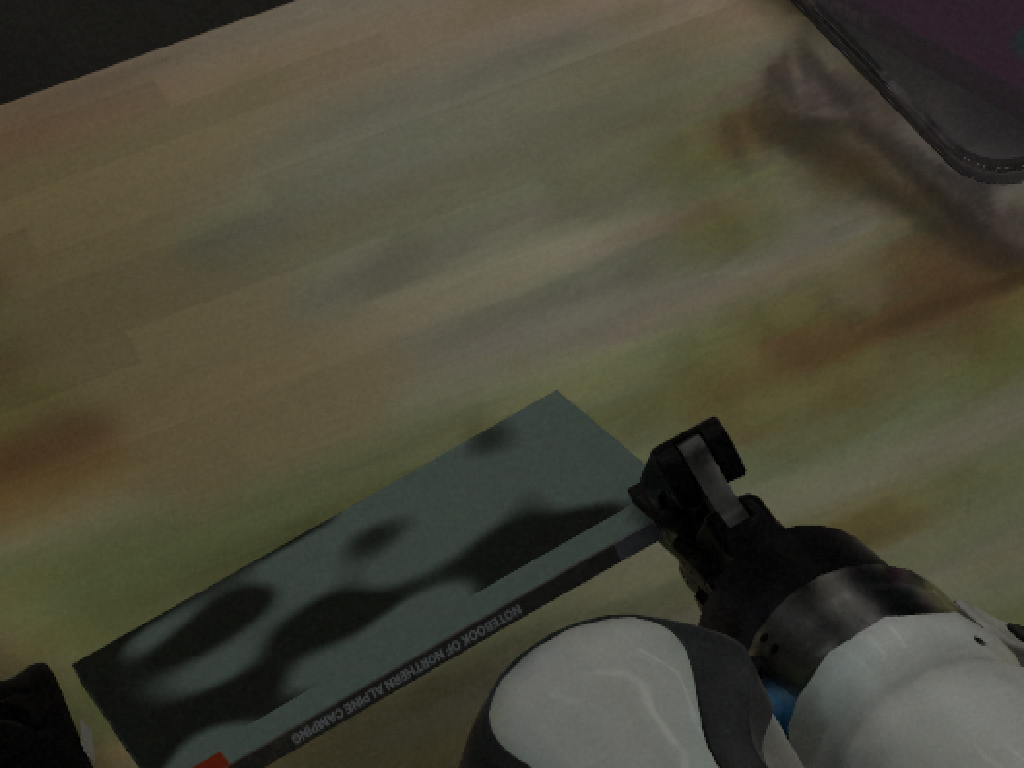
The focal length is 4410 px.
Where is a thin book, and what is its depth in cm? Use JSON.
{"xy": [249, 683], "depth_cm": 167.3}
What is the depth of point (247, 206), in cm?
206.7
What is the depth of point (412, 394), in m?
1.980
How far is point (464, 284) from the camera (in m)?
2.023
